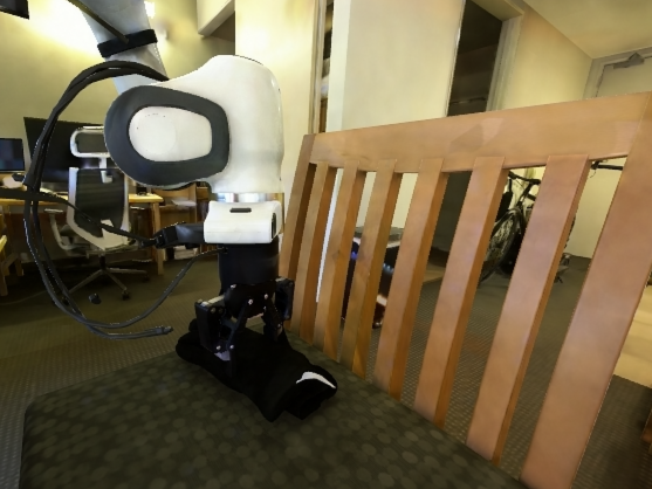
Along the camera's viewing axis, the point at <36, 461> is 25.1 cm out.
From the viewpoint, the point at <66, 348> is farther than the point at <150, 142> by approximately 121.4 cm.
In the depth comparison of the point at <645, 255> and the point at <143, 377>, the closer one is the point at <645, 255>.
Between the point at <543, 372> and the point at <258, 398>, the one more in the foreground is the point at <258, 398>.
The distance of the point at <645, 255> from the point at <543, 372> is about 188.4 cm.
The point at <258, 398> lies at a distance from the point at <66, 348> of about 186.0 cm.
The direct distance between the point at <36, 461> and the point at <143, 377> works out to 14.1 cm.
